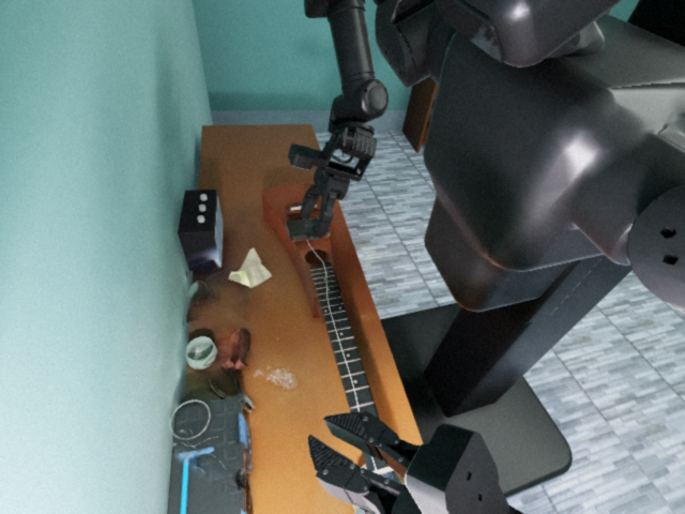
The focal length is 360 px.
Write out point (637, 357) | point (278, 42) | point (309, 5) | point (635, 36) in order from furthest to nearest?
point (278, 42)
point (637, 357)
point (309, 5)
point (635, 36)

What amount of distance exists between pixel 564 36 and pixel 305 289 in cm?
72.4

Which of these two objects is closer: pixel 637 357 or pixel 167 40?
pixel 167 40

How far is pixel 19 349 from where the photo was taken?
0.848 feet

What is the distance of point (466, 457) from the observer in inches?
8.16

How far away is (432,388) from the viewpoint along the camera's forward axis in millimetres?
1068

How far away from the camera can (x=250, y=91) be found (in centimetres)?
240.6

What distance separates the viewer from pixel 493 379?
87.9 cm

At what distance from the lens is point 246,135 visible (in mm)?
1413

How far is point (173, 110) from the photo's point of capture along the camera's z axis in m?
1.008

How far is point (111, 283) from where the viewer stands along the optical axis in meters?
0.437

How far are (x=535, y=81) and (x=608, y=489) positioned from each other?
4.967 ft

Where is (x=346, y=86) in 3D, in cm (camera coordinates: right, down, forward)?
(0.8, -35.5, 74.8)

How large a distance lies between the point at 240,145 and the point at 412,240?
106.1cm

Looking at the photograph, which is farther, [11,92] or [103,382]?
[103,382]

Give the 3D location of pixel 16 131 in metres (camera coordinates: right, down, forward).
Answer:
(-0.257, -0.099, 0.284)

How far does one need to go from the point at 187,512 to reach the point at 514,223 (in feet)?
1.887
